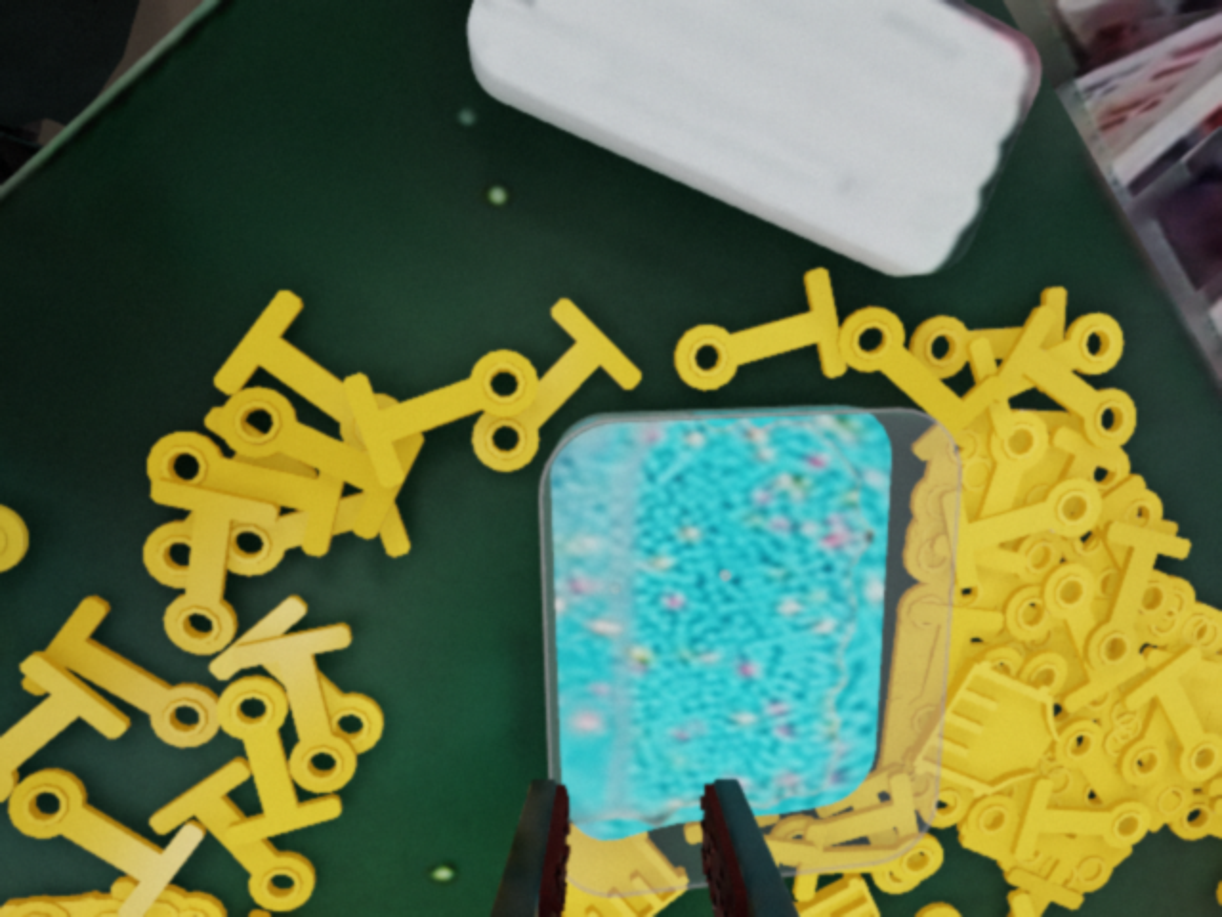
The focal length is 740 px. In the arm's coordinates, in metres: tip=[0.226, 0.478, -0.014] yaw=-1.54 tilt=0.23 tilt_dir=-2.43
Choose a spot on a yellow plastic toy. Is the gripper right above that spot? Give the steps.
Yellow plastic toy: pixel (275, 545)
Going straight down, the gripper lands at: (590, 654)
Gap right in the picture ≈ -0.094 m
Gap up in the picture ≈ 0.039 m
Picture right, in the arm's axes = (cos(yaw), sin(yaw)) = (cos(-1.54), sin(-1.54)) = (0.031, -1.000)
Picture up, in the arm's axes = (-sin(yaw), cos(yaw)) = (1.000, 0.031)
Move = gap right * picture right + gap up * picture up = -0.094 * (0.031, -1.000) + 0.039 * (1.000, 0.031) = (0.036, 0.095) m
New position = tip + move = (0.226, 0.478) + (0.036, 0.095) = (0.262, 0.573) m
Length of the move = sqrt(0.036^2 + 0.095^2) = 0.102 m
Lined up (within 0.02 m)? 0.102 >= 0.02, so no
